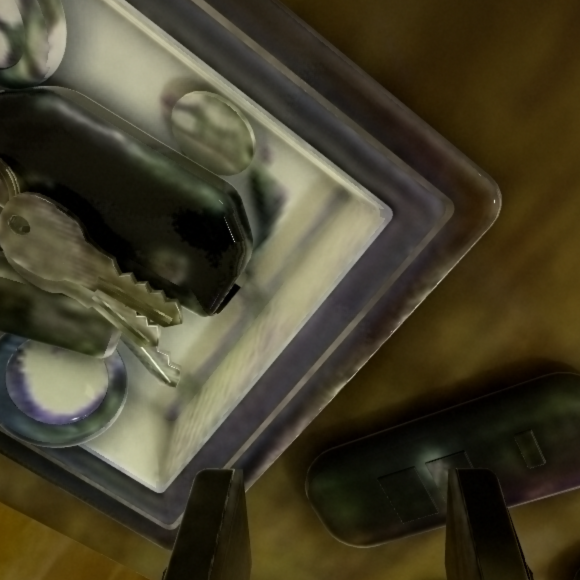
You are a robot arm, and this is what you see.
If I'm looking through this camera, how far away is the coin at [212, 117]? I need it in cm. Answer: 15.1 centimeters
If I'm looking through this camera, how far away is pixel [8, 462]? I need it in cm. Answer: 22.5 centimeters
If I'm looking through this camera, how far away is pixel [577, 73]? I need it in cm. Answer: 15.0 centimeters
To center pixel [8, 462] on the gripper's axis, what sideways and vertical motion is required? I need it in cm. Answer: left 11.5 centimeters, down 6.5 centimeters
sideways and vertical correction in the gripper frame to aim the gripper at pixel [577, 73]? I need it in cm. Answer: right 5.2 centimeters, up 6.0 centimeters
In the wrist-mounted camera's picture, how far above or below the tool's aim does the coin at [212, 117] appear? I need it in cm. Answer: up 5.1 centimeters
